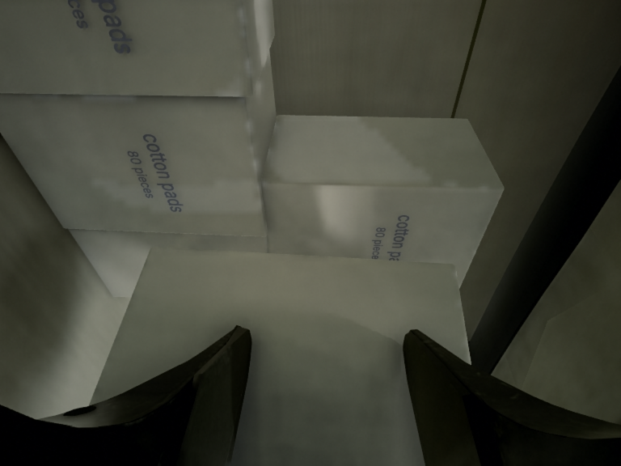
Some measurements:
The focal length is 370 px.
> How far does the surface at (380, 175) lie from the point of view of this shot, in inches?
9.2 in.
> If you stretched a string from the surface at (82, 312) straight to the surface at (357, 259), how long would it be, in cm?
23.4 cm.
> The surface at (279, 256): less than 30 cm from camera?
Yes.
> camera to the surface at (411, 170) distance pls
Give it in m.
0.238 m.
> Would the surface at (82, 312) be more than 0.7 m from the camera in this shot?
No.
